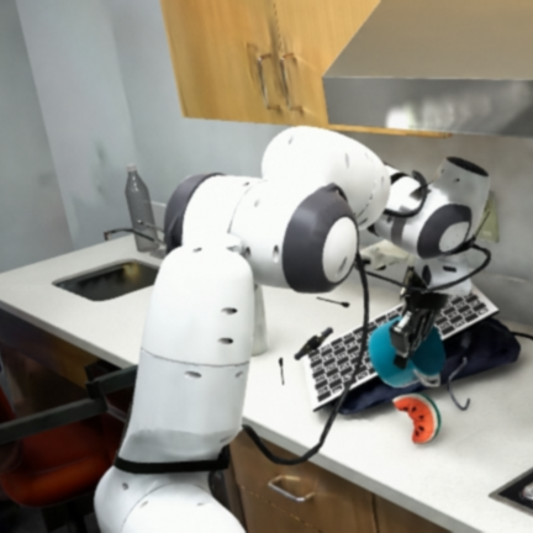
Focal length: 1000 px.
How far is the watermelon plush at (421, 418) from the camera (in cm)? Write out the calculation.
Actual size ~ 8.7 cm
Opposite edges: (409, 393), (432, 440)
Size in pixels = sqrt((432 - 409)**2 + (440 - 393)**2) = 52 px
Distance from the camera = focal length * actual size / size in pixels = 1000 * 8.7 / 52 = 167.3 cm
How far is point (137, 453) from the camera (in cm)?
100.8
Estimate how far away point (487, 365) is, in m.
1.913
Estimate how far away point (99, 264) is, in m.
3.067
